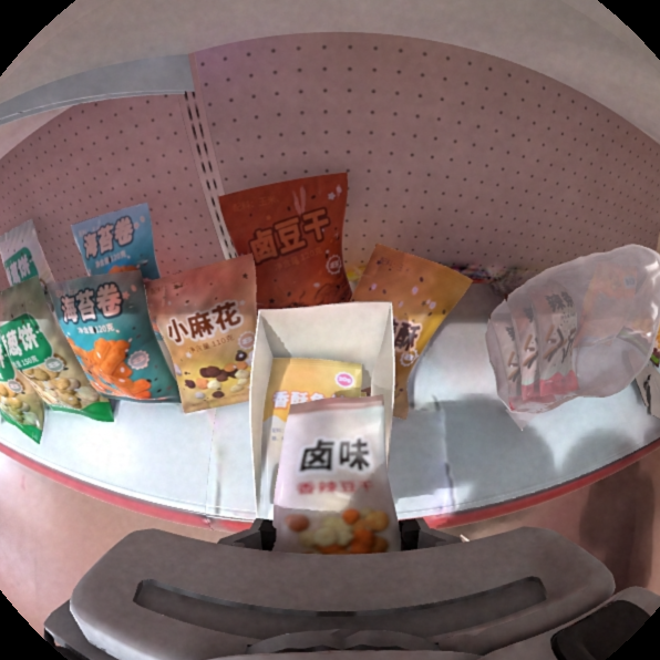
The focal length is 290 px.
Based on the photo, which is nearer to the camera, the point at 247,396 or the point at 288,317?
the point at 288,317

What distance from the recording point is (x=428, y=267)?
302 mm

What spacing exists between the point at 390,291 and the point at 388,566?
271 mm

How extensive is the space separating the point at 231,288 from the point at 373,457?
8.03 inches

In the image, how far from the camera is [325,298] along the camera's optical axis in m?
0.36

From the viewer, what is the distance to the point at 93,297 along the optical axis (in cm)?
22.8

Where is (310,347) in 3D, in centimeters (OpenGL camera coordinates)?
(-1.8, -1.6, -27.5)

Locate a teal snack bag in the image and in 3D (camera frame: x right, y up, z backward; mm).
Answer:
(121, 313), at (-207, 16, -238)

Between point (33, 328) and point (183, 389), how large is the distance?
222 mm

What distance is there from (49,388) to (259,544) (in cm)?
38.3

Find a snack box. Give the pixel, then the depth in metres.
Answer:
[354, 332], 0.250 metres

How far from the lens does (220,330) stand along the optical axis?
0.28 m

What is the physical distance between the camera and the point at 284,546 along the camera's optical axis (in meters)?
0.13

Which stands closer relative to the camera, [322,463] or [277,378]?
[322,463]

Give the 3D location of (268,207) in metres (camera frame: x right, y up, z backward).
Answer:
(-0.066, 0.130, -0.287)

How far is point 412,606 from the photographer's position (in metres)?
0.06

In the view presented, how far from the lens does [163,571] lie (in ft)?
0.23

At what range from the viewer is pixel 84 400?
308 mm

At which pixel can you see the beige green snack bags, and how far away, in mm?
(60, 368), 266 mm

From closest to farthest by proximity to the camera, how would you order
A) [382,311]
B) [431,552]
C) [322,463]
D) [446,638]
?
[446,638] < [431,552] < [322,463] < [382,311]
